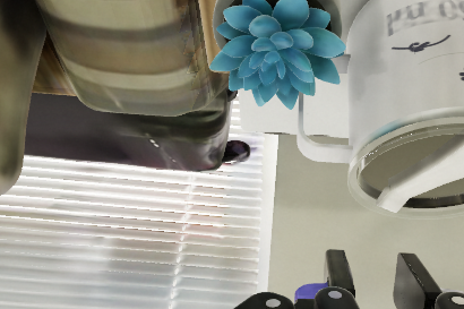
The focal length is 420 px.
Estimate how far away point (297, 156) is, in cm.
80.4
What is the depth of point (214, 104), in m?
0.628
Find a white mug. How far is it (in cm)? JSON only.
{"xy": [431, 60], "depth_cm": 19.0}
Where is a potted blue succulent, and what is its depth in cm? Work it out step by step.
Pixel: (254, 23)
Edge pixels: (220, 50), (344, 50)
Apparent size = 344 − 220 = 124 px
True size ≈ 5.3 cm
Distance from the camera = focal length × true size / apparent size = 420 × 5.3 / 124 = 18.0 cm
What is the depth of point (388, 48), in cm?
20.6
